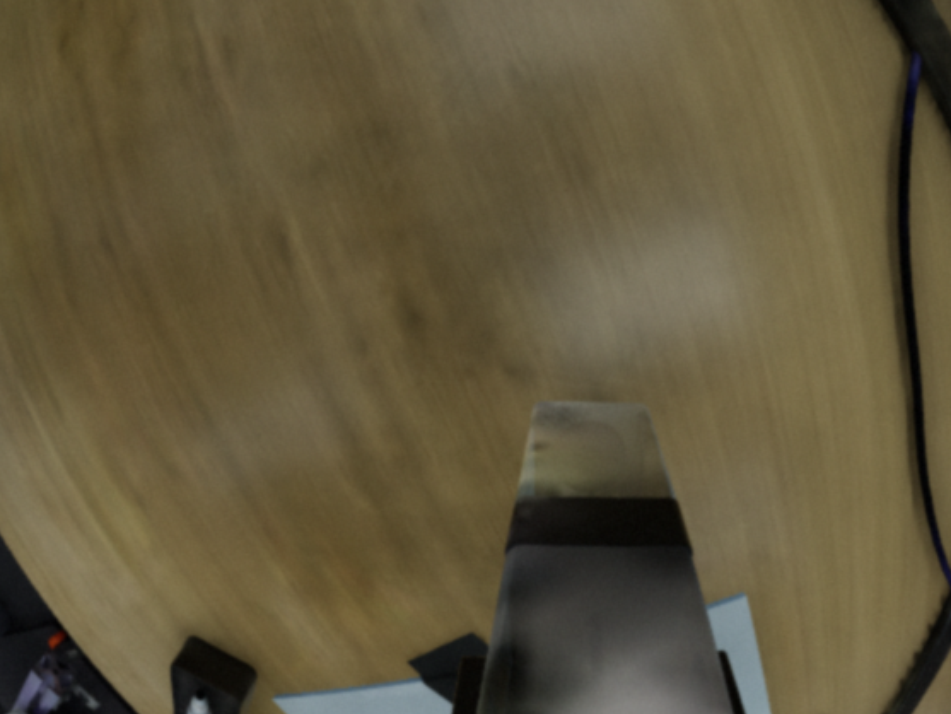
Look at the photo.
**Question:** Still short of the marker after the jaws advance 10 centimetres straight ahead? Write 1 for yes and 0 for no.
**Answer:** 0

**Question:** Could you tell me how far to the left or right the marker is from the fingers (centimetres)? Round it. Spell it out.
**Answer:** left by twenty-two centimetres

**Question:** Gripper-frame vertical error to the marker (centimetres)? Round it. Spell it out.
**Answer:** down by sixteen centimetres

